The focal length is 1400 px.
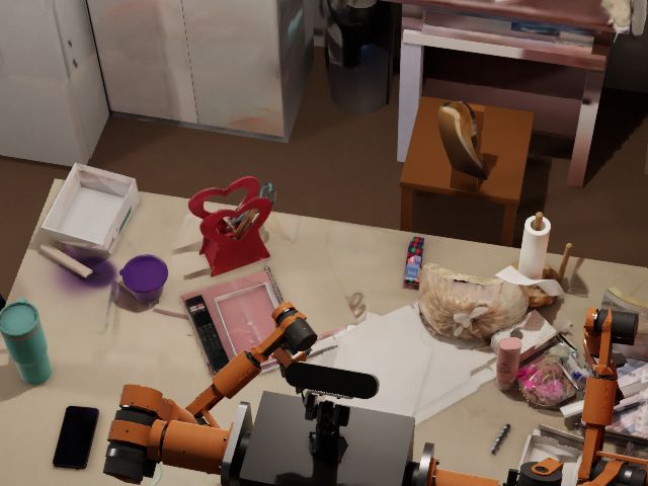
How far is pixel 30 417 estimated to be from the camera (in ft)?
10.669

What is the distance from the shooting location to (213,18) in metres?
4.352

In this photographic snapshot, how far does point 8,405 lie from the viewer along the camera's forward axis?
10.738 feet

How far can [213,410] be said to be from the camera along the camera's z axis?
325.4 cm

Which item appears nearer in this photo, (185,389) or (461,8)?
(185,389)

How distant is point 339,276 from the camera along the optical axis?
11.414 feet

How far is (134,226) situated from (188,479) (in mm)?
750

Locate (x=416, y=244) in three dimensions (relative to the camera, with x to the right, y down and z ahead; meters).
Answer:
(0.233, 0.004, 3.510)

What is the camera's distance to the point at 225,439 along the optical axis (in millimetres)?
2481

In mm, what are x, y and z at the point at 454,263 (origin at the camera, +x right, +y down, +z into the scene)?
(326, 52, 3497)

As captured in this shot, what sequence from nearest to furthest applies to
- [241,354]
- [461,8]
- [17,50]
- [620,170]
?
[241,354], [461,8], [17,50], [620,170]

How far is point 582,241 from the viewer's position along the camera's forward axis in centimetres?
449.4

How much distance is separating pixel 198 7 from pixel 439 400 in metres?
1.669

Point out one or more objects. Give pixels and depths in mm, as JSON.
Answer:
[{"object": "paper towel roll", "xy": [535, 239], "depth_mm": 3272}, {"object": "black phone", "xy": [73, 428], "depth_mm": 3220}, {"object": "red heart holder", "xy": [216, 227], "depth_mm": 3467}, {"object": "long black remote", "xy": [195, 304], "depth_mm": 3410}, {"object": "white open container", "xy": [86, 191], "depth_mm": 3658}, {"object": "white sheet", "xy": [447, 376], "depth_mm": 3293}]

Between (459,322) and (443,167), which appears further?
(443,167)

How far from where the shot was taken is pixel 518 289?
3.308 meters

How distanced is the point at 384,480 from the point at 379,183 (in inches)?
92.69

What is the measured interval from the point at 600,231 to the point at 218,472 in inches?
91.80
